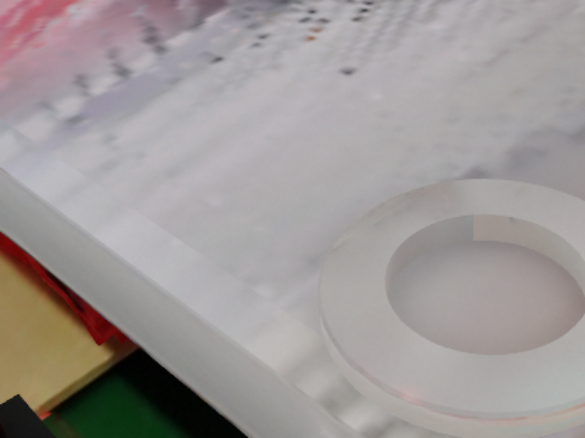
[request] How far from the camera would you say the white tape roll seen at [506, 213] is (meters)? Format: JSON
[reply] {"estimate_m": 0.268}
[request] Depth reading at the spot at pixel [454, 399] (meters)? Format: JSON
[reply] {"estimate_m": 0.213}
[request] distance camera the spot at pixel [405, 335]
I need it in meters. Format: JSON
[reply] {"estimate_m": 0.232}
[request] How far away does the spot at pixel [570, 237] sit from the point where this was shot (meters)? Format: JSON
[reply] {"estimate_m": 0.256}
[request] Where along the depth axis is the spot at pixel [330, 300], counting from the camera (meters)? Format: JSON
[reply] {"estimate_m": 0.247}
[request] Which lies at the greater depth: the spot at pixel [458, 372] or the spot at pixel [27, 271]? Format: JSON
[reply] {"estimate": "spot at pixel [27, 271]"}
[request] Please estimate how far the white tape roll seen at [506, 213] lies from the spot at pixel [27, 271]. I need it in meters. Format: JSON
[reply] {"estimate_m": 0.838}
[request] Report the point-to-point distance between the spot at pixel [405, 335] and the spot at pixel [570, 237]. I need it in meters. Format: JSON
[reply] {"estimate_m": 0.065}
